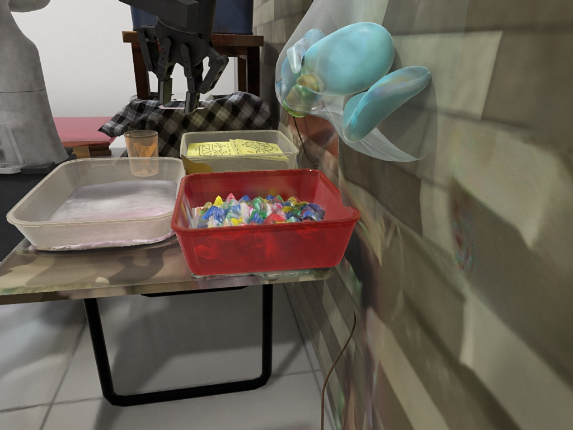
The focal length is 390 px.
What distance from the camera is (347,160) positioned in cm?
42.6

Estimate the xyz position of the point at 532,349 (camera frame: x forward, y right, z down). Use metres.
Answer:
(0.208, 0.130, 0.071)

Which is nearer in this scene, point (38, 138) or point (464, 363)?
point (464, 363)

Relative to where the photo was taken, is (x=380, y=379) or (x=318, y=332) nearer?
(x=380, y=379)

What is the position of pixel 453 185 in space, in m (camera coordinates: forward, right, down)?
(0.256, 0.108, -0.019)

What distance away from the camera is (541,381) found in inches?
7.91

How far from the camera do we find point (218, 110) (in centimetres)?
81.3

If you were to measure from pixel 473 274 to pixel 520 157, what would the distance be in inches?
3.19

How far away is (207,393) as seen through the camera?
0.592m

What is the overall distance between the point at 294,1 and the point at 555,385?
2.310 feet

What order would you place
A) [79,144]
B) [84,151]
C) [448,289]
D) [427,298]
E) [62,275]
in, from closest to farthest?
[448,289]
[427,298]
[62,275]
[79,144]
[84,151]

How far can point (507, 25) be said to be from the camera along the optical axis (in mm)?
213

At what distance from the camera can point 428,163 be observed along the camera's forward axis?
27.4cm

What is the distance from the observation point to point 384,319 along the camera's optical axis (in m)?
0.387

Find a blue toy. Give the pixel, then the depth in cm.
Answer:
(377, 63), 25.8 cm

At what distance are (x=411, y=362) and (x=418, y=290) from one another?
6.2cm

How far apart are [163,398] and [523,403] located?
1.673ft

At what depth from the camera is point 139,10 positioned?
2.583ft

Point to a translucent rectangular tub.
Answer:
(48, 194)

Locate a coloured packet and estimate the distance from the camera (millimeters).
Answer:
[299, 210], 519 millimeters
